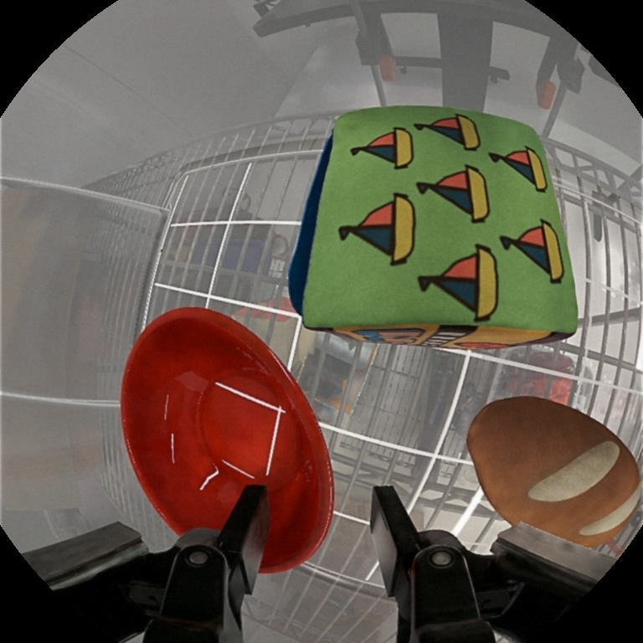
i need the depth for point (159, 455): 15.3 cm.
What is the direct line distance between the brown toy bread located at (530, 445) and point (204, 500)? 20.2 cm.
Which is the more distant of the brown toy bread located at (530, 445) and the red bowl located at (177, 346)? The red bowl.
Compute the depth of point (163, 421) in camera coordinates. 16.3 cm.
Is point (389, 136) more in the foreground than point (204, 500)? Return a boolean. True
